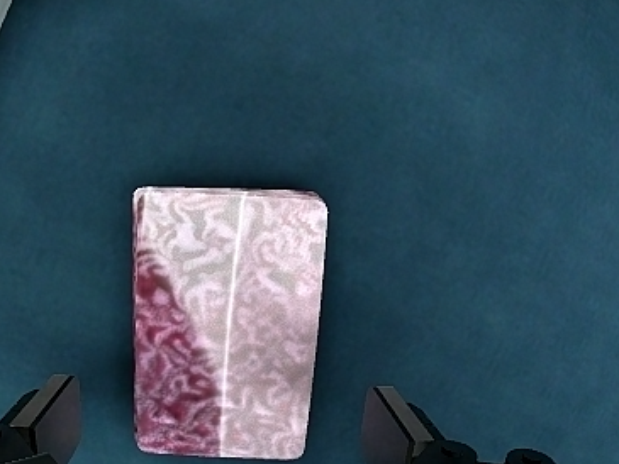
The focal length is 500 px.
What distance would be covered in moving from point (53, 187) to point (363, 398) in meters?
0.129

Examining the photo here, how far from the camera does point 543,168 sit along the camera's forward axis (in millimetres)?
175

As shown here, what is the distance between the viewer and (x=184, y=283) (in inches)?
5.82

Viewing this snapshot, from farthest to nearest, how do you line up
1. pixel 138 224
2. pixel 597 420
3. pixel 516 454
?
1. pixel 597 420
2. pixel 138 224
3. pixel 516 454

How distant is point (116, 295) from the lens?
0.155m

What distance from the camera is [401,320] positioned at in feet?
0.562

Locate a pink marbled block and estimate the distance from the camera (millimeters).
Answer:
(238, 378), 153 millimeters

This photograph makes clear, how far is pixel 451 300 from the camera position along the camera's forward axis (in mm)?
174

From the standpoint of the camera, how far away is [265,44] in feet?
0.510

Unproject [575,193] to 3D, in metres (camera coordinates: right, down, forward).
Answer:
(0.104, -0.017, 0.179)

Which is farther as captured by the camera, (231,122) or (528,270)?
(528,270)

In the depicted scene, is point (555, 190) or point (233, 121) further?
point (555, 190)

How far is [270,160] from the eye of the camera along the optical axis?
0.159m

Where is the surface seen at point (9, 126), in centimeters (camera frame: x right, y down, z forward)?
(-9.7, -3.8, 14.4)

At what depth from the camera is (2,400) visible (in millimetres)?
151

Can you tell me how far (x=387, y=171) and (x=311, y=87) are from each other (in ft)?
0.121

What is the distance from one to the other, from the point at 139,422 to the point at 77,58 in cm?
12.3

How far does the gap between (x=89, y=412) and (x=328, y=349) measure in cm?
8.7
